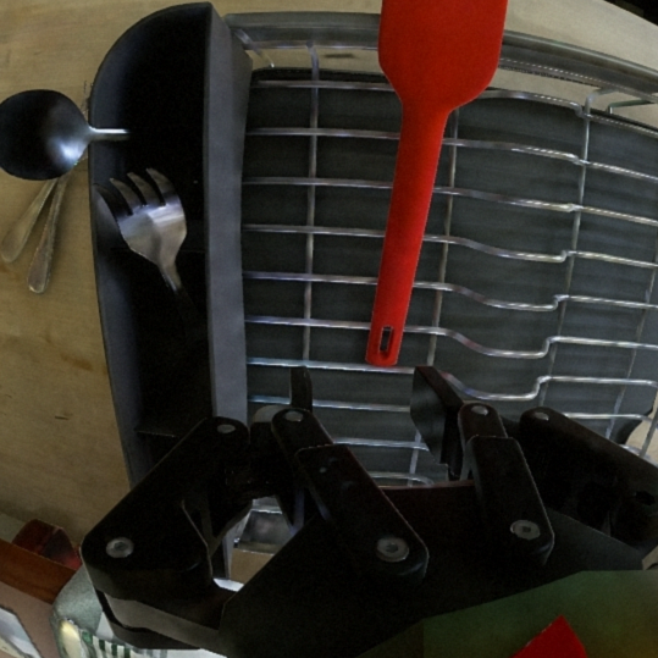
Who's closer to the camera, the folded paper card seen at (6, 639) or the dish rack seen at (570, 61)?
The dish rack.
If I'm looking through this camera, how far away is the silver spoon seen at (60, 134)?
14.6 cm.
Where along the depth axis is the fork seen at (162, 224), counting from the camera?
17.2 cm.
